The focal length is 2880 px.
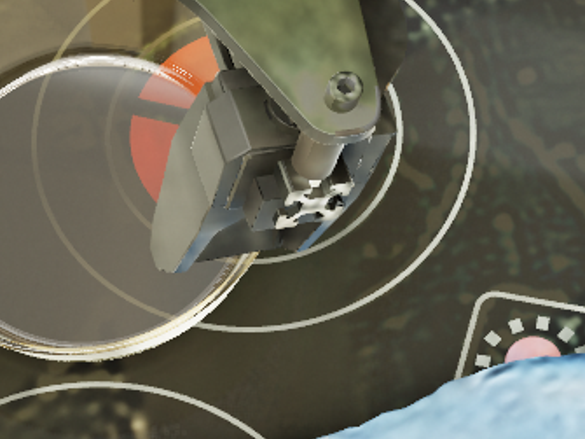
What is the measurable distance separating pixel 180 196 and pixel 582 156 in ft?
0.61

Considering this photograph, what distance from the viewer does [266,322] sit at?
59.3 cm

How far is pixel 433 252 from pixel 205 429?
0.06 metres

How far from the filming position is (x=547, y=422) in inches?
22.36

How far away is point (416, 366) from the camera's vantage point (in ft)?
1.93

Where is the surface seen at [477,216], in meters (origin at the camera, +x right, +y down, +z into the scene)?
(0.039, -0.001, 0.600)

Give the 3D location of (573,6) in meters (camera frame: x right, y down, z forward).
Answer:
(0.060, -0.046, 0.620)

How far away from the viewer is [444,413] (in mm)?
570

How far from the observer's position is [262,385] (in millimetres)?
587

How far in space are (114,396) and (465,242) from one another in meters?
0.08

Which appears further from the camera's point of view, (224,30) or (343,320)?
(343,320)

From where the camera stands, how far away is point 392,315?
1.943 feet

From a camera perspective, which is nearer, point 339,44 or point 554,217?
point 339,44

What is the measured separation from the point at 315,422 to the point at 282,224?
16.9 centimetres

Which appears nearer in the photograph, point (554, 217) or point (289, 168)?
point (289, 168)

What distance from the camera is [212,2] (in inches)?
15.92

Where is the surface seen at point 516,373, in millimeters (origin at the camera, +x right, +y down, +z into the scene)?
(45, 31, 574)

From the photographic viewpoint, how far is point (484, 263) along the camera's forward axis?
1.954ft

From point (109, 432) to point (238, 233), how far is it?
0.14 meters

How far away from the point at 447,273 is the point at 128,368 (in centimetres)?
6.9

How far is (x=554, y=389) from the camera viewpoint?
22.48 inches
